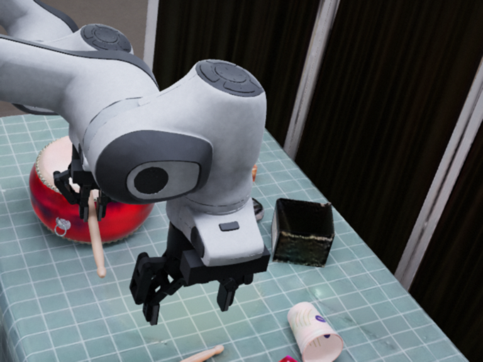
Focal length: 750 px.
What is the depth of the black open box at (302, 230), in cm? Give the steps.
Actual size ≈ 13.2 cm
Edge pixels: (299, 265), (305, 201)
Apparent size = √((305 − 299)² + (265 − 201)²) = 64 px
Distance from the camera = focal length × actual size ÷ apparent size = 750 × 13.2 ÷ 64 = 154.7 cm
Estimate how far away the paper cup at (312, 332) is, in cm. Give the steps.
Actual size ≈ 6.3 cm
Edge pixels: (296, 339), (330, 326)
Apparent size = √((330 − 296)² + (339 − 326)²) = 36 px
Distance from the camera = focal length × actual size ÷ apparent size = 750 × 6.3 ÷ 36 = 131.2 cm
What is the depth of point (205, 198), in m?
0.757
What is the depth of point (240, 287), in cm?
139.8
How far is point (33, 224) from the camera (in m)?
1.450
